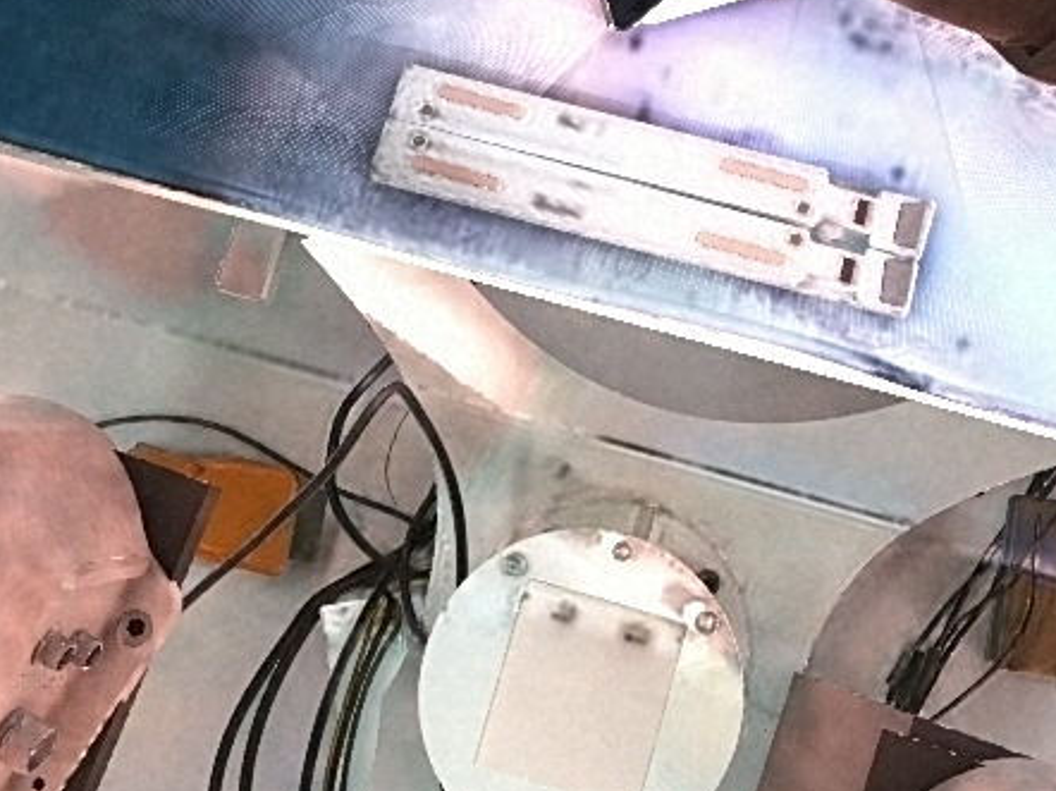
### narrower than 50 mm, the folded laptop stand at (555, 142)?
No.

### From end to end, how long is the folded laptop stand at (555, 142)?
271 mm.

